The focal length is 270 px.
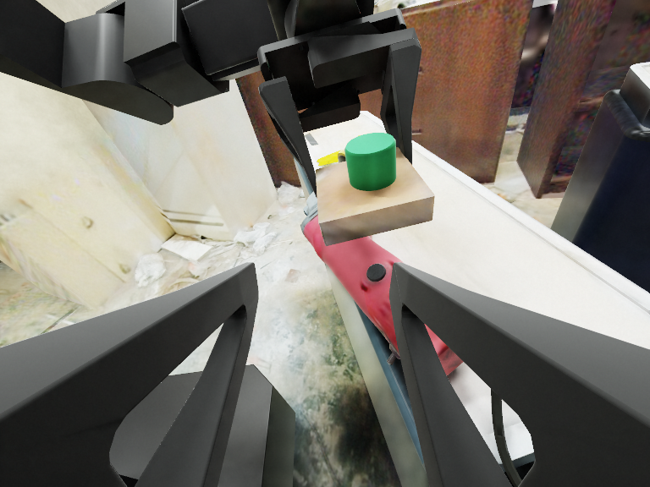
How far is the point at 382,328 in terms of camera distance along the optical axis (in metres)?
0.218

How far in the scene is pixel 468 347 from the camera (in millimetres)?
46

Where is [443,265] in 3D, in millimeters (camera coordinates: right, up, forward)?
(132, -25, 304)

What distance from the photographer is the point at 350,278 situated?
0.255m

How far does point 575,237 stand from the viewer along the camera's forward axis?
652 mm

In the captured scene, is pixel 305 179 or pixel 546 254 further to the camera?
pixel 305 179

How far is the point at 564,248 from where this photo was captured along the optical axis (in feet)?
0.935

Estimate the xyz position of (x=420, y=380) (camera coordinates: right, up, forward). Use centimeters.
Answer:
(2.4, -3.4, 6.9)

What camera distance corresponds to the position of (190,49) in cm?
30.2

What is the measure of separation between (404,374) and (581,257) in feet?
1.000

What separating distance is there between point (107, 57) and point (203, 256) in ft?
4.373

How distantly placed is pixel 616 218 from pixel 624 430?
797mm

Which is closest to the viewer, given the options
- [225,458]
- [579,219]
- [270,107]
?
[270,107]

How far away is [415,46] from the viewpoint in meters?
0.174

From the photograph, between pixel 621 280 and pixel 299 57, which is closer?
pixel 299 57

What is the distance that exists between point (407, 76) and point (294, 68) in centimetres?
8.2

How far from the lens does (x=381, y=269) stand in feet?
0.775
